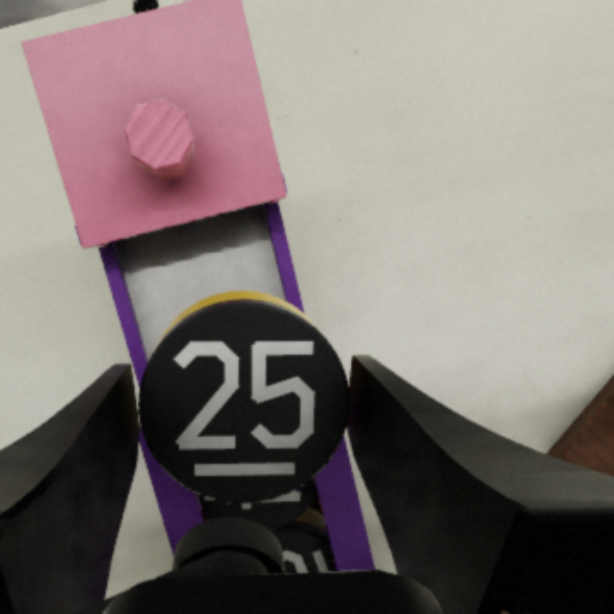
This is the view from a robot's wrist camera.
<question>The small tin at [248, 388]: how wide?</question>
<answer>51 mm, roughly.</answer>
